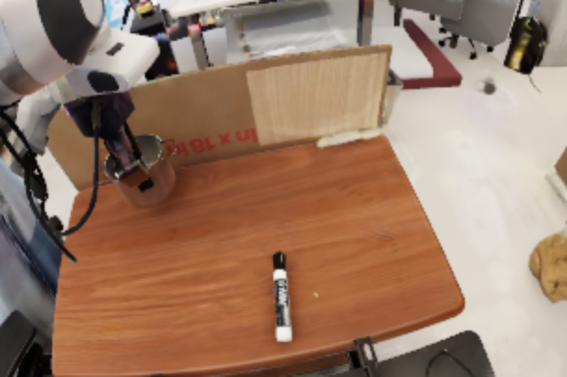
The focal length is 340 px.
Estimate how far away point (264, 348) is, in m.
0.370
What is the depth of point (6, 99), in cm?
15.9
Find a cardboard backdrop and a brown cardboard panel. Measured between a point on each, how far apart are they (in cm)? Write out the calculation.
Cardboard backdrop: pixel (184, 108), depth: about 48.6 cm
Brown cardboard panel: pixel (342, 101), depth: about 54.8 cm
Gap in the image plane: about 24.9 cm
Depth gap = 54.8 - 48.6 = 6.2 cm
Distance = sqrt(gap in the image plane^2 + depth gap^2) = sqrt(24.9^2 + 6.2^2) = 25.7 cm
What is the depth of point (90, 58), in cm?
24.2
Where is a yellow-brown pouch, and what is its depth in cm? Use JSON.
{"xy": [562, 268], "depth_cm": 106.4}
